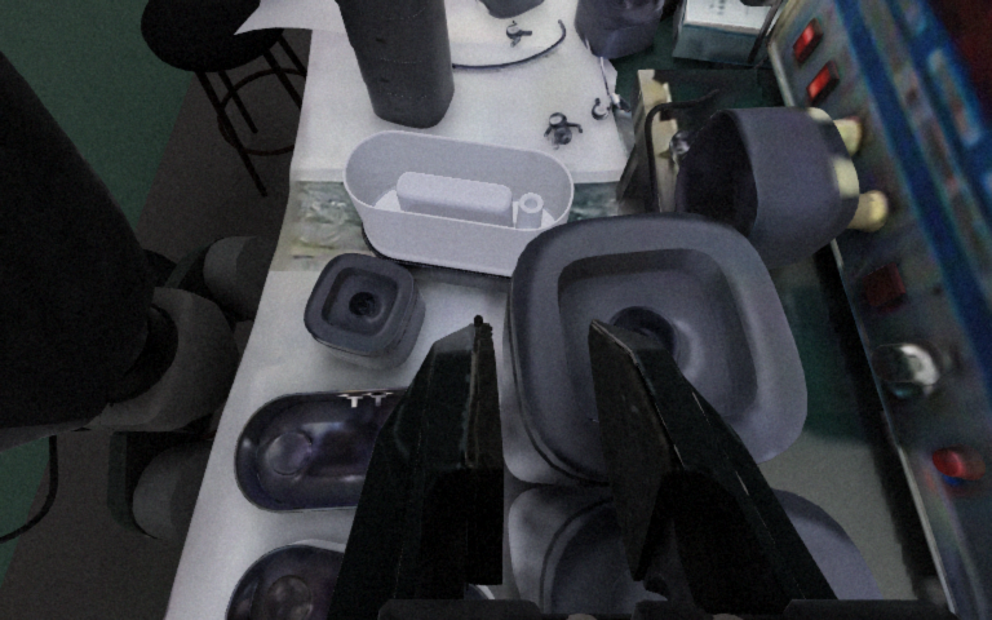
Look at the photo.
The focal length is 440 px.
Let me know if the spot at (x=845, y=94) or the housing located at (x=798, y=160) is nearer to the fingertips. The housing located at (x=798, y=160).
Let me know if the spot at (x=332, y=278) or the dark grey tapered column located at (x=428, y=74) is nearer to the fingertips. The spot at (x=332, y=278).
Side of the spot at (x=903, y=514) with respect to the end effector: left or right? Right.
From the gripper's perspective, how far above or below its aim is the spot at (x=903, y=514)? Roughly is fine. Say it as you would aloud. Down fifteen centimetres.
